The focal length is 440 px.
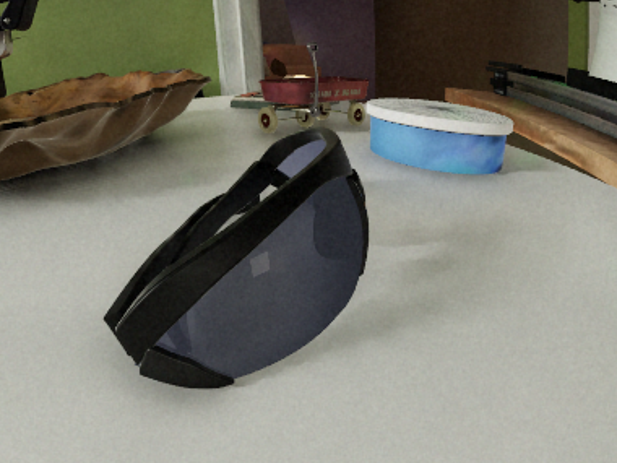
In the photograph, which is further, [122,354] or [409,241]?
[409,241]

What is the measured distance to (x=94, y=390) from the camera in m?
0.08

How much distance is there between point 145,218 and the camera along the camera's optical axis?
17.8 centimetres

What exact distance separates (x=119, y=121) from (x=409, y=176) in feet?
0.59

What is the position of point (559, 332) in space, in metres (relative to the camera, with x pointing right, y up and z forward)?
(0.077, -0.026, 0.115)

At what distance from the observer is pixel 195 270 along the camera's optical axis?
79mm

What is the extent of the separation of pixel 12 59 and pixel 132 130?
0.94 meters

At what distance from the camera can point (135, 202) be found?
19.7 cm

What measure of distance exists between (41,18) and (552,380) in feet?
3.98

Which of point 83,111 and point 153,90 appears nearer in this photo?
point 83,111

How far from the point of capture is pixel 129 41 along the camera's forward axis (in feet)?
3.31

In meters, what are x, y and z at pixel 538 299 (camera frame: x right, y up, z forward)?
(0.077, -0.020, 0.131)

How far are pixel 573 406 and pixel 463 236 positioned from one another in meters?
0.09

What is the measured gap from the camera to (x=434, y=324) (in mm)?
117

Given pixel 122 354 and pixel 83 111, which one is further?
pixel 83 111

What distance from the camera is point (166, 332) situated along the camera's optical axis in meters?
0.08

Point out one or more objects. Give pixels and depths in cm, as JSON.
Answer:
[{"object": "black sunglasses", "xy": [297, 237], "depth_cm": 9.4}, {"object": "red toy wagon", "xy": [330, 91], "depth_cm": 35.2}, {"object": "wooden tray", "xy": [145, 104], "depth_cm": 25.6}]

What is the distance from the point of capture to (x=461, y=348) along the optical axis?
0.352ft
